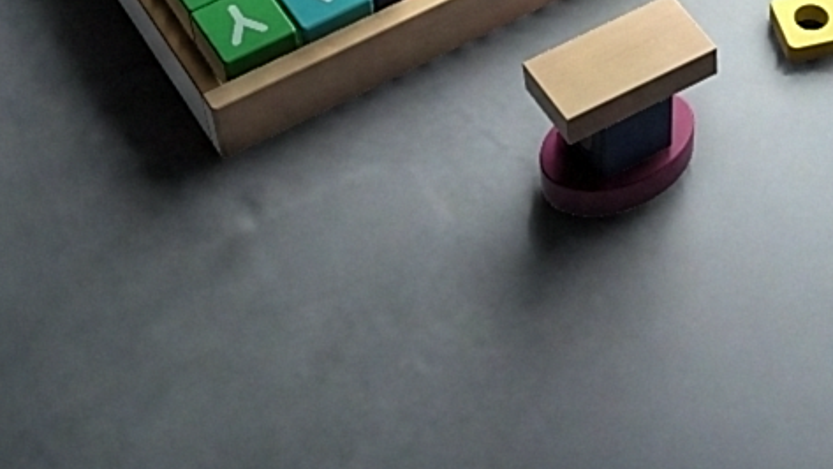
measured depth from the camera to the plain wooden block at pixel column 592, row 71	71 cm
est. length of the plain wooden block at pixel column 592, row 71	6 cm
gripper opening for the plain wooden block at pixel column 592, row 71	3 cm
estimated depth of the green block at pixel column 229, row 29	77 cm
